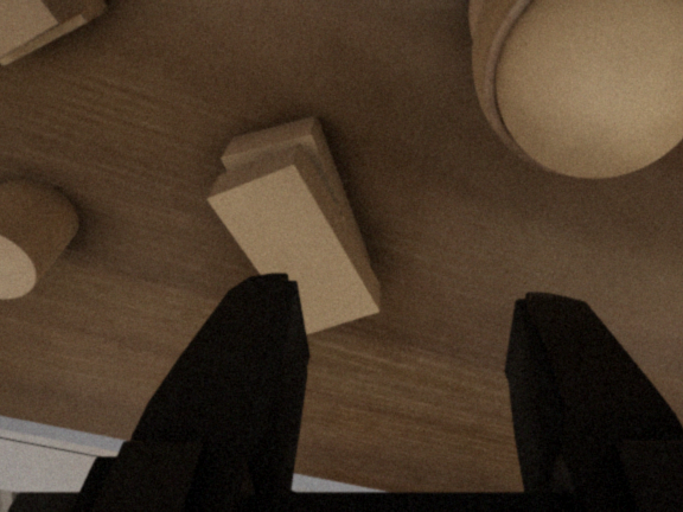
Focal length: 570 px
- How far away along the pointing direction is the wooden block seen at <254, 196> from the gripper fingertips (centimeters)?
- Something like 6.3 cm.
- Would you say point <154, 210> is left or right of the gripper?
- Left, that's it.
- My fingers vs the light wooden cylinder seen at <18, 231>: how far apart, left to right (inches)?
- Roughly 4.7 in to the left for the light wooden cylinder seen at <18, 231>.
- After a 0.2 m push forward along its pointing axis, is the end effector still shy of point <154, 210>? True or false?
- False
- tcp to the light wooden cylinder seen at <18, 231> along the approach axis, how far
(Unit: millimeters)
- Approx. 66 mm.
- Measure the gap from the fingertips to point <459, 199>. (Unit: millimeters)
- Around 100 mm, I'd say.
